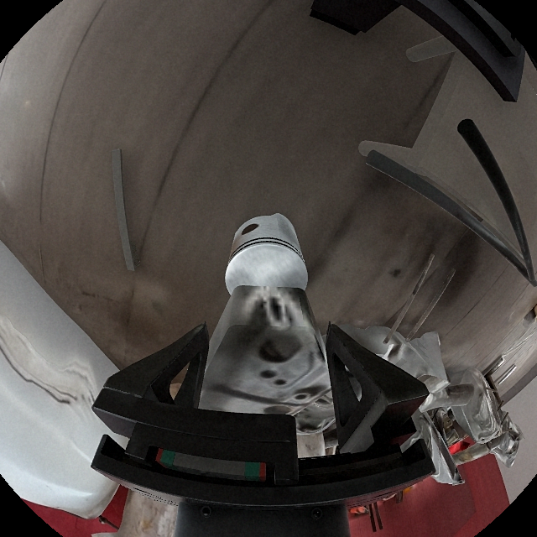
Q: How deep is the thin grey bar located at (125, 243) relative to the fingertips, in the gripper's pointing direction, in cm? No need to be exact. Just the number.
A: 11
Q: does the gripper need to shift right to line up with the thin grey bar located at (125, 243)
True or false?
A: False.
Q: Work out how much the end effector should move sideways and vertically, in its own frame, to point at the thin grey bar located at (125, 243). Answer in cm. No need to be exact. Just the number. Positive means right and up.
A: [-16, 2]
